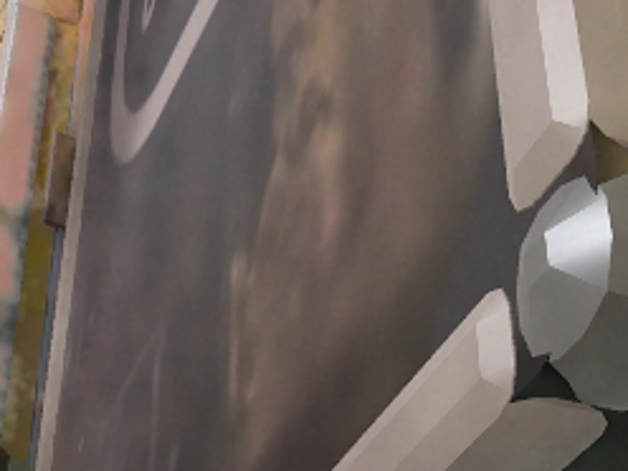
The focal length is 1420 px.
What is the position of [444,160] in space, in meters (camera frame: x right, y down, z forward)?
(0.008, -0.005, 0.089)

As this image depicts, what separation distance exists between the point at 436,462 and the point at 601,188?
20mm

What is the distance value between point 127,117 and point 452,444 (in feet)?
0.447

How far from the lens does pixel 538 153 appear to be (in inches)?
2.94

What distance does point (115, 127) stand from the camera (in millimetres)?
216

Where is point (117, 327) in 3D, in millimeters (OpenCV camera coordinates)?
(-24, 11, 179)

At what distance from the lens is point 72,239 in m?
0.227

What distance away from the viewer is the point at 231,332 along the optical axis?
128 millimetres

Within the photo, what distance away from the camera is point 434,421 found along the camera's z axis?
0.080 m

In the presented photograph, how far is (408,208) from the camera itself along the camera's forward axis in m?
0.093

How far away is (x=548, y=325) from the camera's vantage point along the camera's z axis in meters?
0.070

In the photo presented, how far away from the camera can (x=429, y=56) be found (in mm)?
96

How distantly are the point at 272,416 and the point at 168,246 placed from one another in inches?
2.09

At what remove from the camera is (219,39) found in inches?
6.31

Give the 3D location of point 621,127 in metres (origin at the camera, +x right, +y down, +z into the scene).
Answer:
(0.016, -0.006, 0.072)

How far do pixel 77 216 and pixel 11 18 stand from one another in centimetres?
15.4
